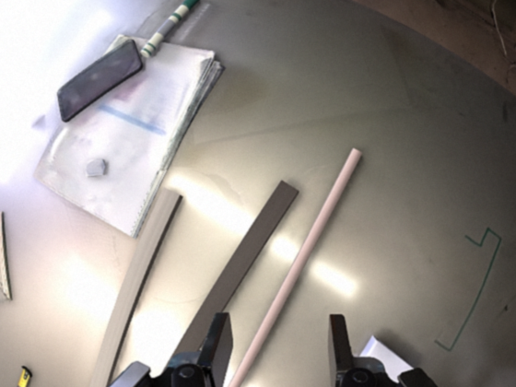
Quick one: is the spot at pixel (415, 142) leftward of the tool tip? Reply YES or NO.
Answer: NO
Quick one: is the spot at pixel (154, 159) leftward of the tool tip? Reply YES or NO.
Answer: YES
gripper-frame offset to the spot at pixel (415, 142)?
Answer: Right 17 cm, up 6 cm, forward 31 cm
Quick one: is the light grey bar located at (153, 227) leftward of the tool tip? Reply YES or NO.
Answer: YES
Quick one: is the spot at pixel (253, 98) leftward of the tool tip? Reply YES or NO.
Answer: YES
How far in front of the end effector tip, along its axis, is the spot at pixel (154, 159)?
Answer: Roughly 29 cm
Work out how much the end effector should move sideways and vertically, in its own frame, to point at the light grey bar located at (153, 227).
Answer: Left 18 cm, down 4 cm
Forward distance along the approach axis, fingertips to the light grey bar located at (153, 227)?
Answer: Roughly 24 cm
